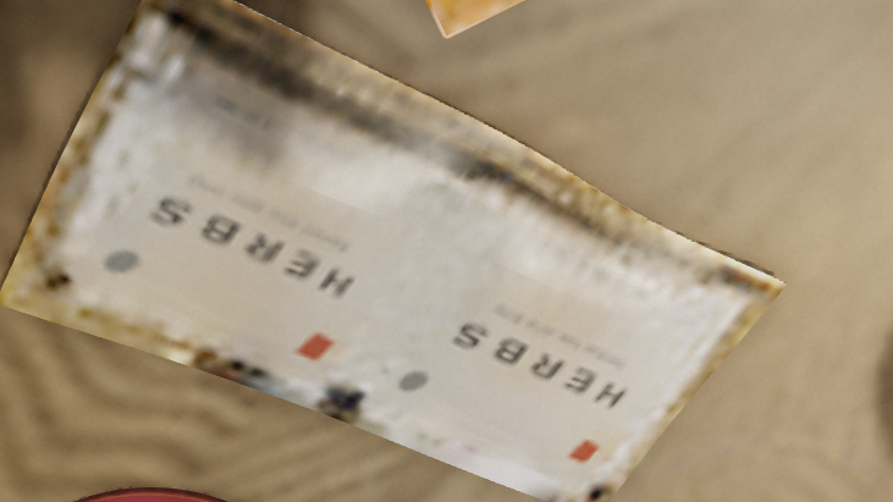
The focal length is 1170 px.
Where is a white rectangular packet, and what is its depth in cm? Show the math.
Location: (404, 305)
Edges: (73, 131), (670, 423)
Apparent size = √((670 − 73)² + (423 − 131)²) = 665 px
True size ≈ 15.6 cm
Distance = focal length × true size / apparent size = 1170 × 15.6 / 665 = 27.4 cm
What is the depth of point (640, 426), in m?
0.293
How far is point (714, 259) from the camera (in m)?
0.268
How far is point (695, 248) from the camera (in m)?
0.267
